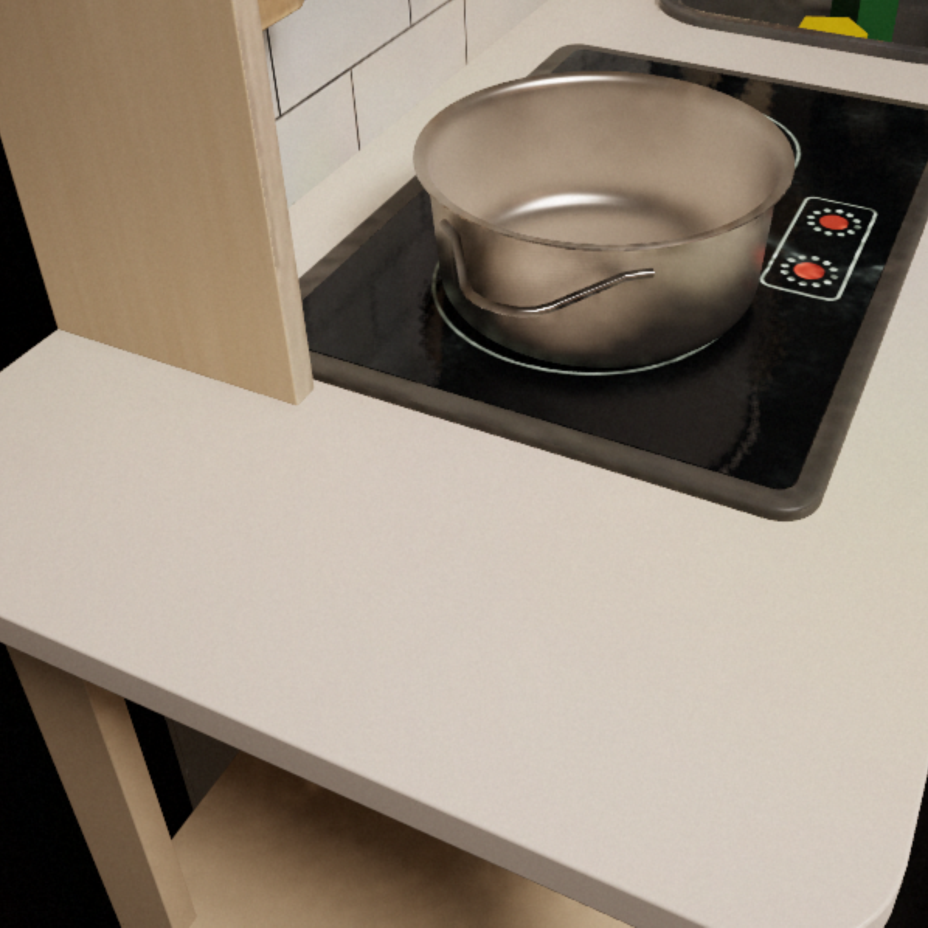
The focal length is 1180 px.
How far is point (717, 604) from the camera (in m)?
0.30
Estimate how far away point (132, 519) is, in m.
0.33
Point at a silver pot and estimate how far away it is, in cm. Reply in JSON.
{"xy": [579, 180], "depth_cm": 45.0}
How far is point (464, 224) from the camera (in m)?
0.35
